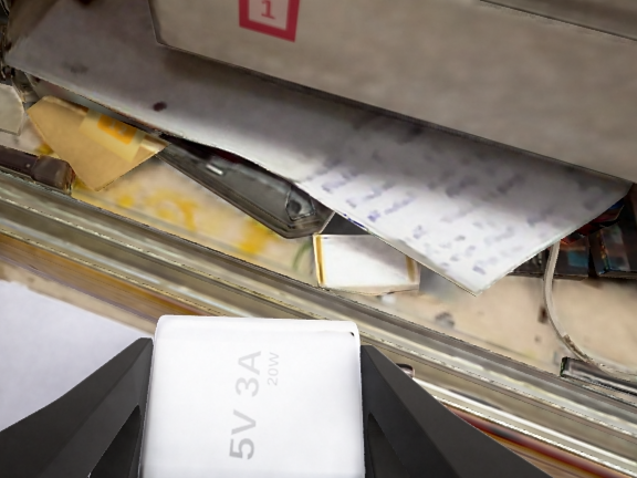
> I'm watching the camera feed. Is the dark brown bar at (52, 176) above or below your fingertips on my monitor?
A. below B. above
B. above
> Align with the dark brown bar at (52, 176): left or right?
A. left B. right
A. left
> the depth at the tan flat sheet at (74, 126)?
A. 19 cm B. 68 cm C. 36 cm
A. 19 cm
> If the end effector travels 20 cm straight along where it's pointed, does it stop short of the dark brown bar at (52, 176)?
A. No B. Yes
A. No
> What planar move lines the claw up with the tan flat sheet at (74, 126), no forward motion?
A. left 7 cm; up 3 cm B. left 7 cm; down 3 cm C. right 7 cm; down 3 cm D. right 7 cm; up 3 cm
A. left 7 cm; up 3 cm
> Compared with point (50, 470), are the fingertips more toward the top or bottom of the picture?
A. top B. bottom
A. top
